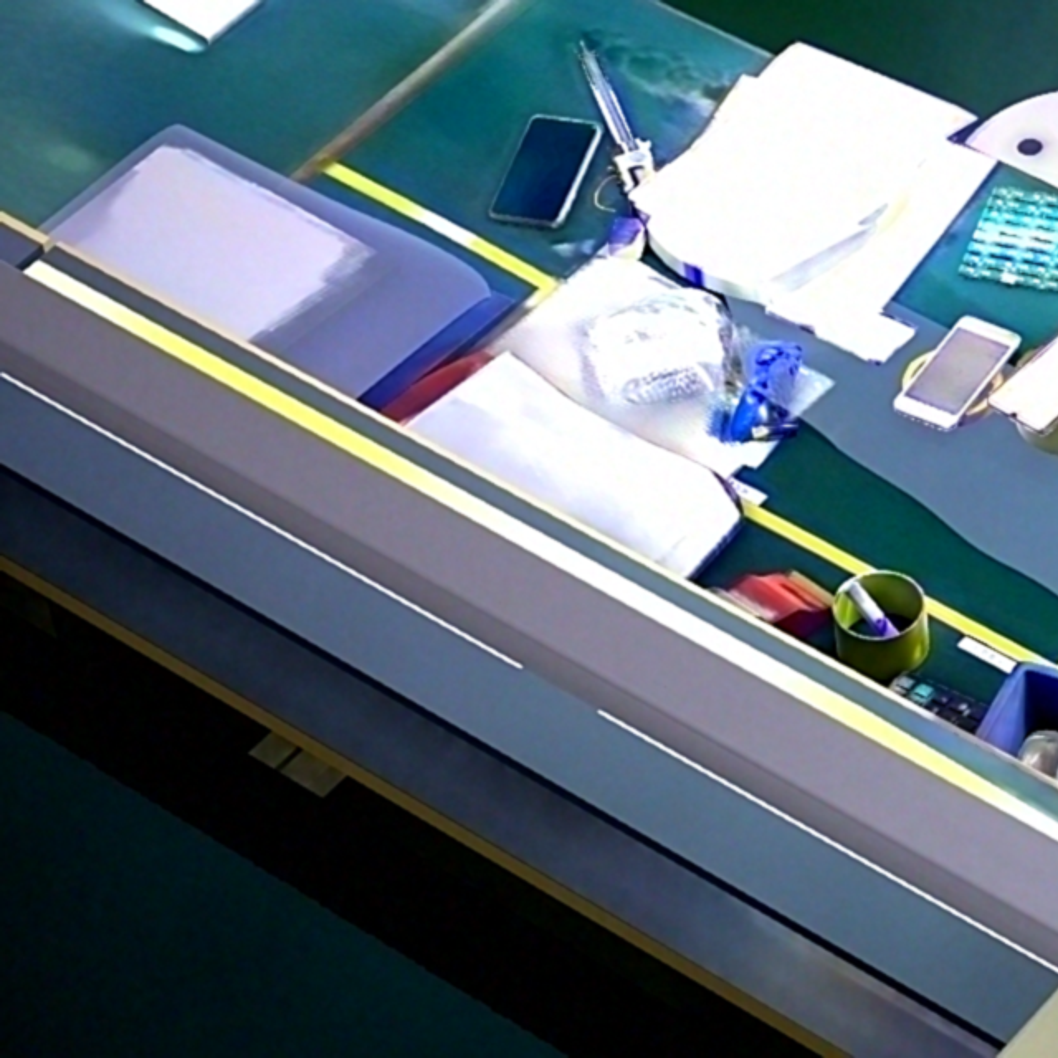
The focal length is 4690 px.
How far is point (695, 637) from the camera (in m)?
4.081
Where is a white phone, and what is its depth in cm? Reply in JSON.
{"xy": [982, 347], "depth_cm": 447.9}
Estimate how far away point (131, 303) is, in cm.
442.4
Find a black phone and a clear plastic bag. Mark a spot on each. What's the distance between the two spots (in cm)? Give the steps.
Black phone: pixel (556, 177), depth ≈ 471.3 cm
Clear plastic bag: pixel (695, 343), depth ≈ 451.5 cm
Difference in the image plane ≈ 22.7 cm
Depth difference = 471.3 − 451.5 = 19.8 cm
Distance = √(difference in the image plane² + depth difference²) = √(22.7² + 19.8²) = 30.1 cm
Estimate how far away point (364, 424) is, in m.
4.291
